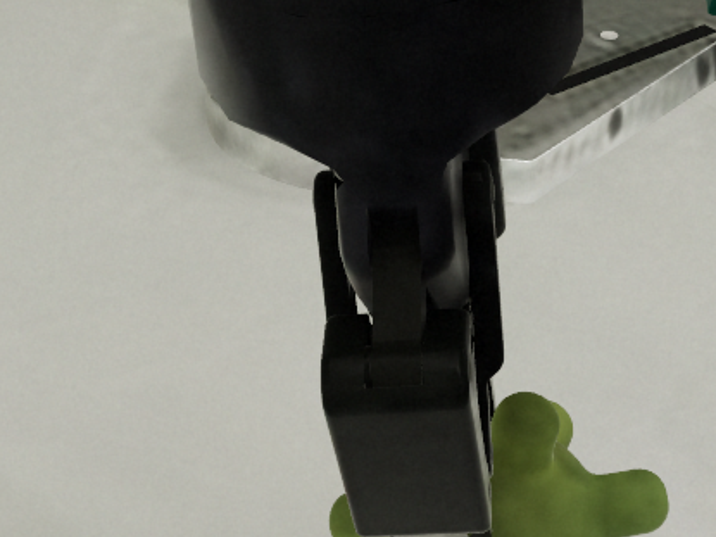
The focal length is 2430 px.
If I drew a straight line from the light green knobbed ball near 542,484 to pixel 95,168, how long would it be?
[a] 688 mm [b] 992 mm [c] 477 mm [d] 1430 mm
[c] 477 mm
How far from the camera would you say pixel 273,529 is?
[a] 491 mm [b] 313 mm [c] 768 mm [d] 1203 mm
[c] 768 mm
Along the viewing direction, how far away is the light green knobbed ball near 542,484?
[a] 323 mm [b] 529 mm
[b] 529 mm
